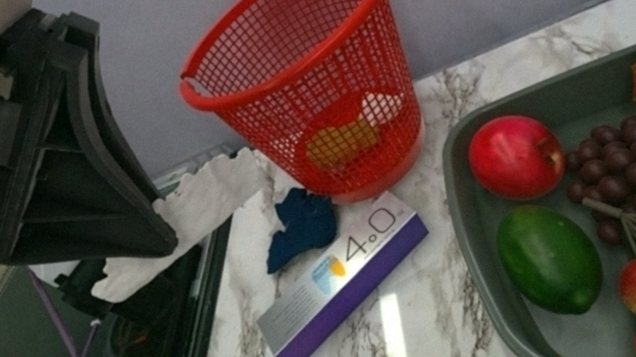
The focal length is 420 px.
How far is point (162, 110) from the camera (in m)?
0.705
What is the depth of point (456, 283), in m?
0.382
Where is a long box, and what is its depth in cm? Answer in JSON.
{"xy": [351, 254], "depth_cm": 41.4}
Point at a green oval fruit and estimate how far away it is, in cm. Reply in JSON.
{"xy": [563, 271], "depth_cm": 28.8}
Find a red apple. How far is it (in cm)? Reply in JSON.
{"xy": [512, 141], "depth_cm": 35.7}
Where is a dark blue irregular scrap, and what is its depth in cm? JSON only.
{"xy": [308, 220], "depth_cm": 50.2}
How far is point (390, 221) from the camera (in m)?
0.415
